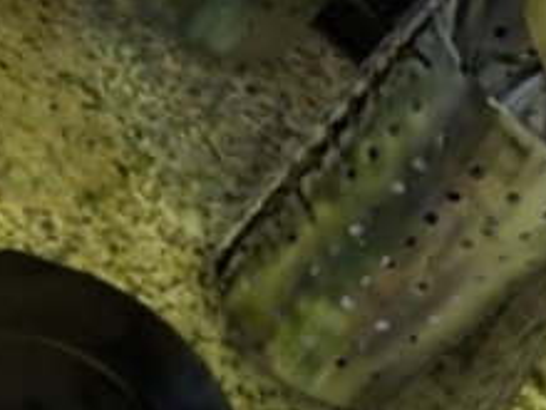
Guess how far the spot at pixel [443, 65] is from the lens. Measure in millimeters.
Roughly 576 mm from the viewpoint.
How far is the spot at pixel [13, 98] from where the picture was taken in millimeters?
I'd estimate 689 mm.
Find the depth of the spot at pixel [294, 222]. Measure in millimeters.
Estimated at 639 mm.
Find the distance between the spot at pixel [266, 252] and the camera. Measure in millimeters.
Looks like 652 mm.
Find the depth of the spot at pixel [447, 321]. Measure in millimeters.
That's 637 mm.
